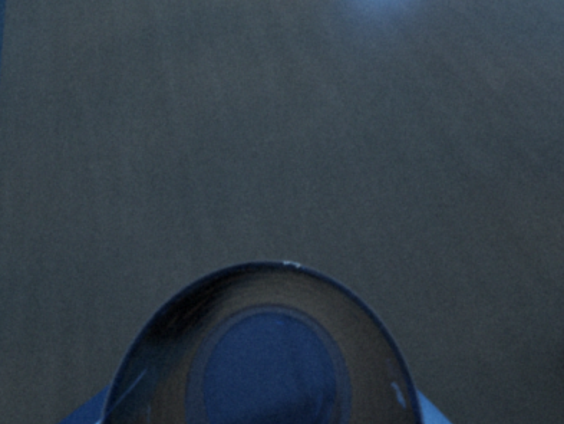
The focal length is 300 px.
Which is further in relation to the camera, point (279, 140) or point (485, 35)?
point (485, 35)

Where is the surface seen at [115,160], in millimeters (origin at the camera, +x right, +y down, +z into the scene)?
(-137, -43, 244)

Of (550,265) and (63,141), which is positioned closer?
(550,265)

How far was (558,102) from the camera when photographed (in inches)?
10.86

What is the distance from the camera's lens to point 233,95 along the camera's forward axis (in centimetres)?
27.4

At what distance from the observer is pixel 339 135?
0.844 ft

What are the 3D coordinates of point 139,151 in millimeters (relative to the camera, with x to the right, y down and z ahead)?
(-119, -51, 248)

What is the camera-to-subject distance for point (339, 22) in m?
0.316

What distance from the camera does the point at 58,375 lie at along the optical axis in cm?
18.2

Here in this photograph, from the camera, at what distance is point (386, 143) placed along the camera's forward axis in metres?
0.255

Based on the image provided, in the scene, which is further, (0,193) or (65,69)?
(65,69)

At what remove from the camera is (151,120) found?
0.261m

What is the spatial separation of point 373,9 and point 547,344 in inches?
13.42

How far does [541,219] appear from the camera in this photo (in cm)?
22.9

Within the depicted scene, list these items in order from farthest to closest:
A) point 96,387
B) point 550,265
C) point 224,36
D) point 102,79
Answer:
point 224,36 > point 102,79 > point 550,265 > point 96,387

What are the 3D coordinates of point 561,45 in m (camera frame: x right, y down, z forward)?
(0.285, -0.171, 0.307)

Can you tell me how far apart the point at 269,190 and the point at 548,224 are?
214 mm

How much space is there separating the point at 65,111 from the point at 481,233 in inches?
14.15

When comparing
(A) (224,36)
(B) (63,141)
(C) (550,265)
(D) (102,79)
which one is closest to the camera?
(C) (550,265)

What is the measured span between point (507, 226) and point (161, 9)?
389 millimetres

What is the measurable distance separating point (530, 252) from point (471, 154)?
8.7 centimetres

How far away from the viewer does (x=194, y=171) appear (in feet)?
0.791

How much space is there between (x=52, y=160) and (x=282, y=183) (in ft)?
0.621
